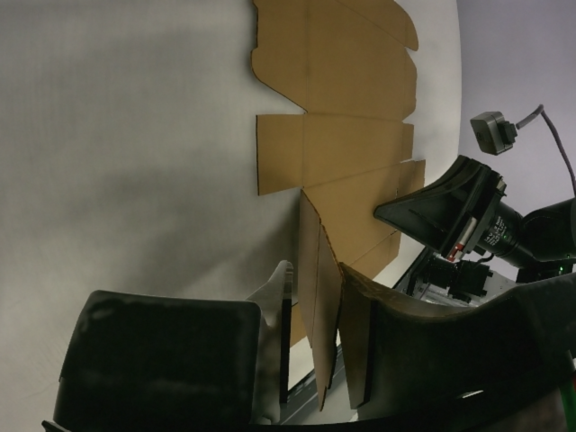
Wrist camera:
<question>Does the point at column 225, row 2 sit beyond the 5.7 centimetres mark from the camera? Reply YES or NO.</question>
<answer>YES</answer>
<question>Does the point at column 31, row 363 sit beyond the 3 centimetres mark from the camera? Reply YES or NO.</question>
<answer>YES</answer>
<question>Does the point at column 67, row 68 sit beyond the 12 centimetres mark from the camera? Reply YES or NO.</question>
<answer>NO</answer>
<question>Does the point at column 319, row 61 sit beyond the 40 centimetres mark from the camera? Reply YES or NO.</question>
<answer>NO</answer>
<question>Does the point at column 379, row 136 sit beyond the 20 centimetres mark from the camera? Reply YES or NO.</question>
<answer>YES</answer>
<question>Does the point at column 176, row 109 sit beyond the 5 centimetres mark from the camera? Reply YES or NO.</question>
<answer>YES</answer>
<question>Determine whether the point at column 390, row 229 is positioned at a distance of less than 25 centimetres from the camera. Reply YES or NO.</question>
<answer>NO</answer>
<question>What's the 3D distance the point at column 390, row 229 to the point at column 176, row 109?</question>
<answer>~28.6 centimetres</answer>
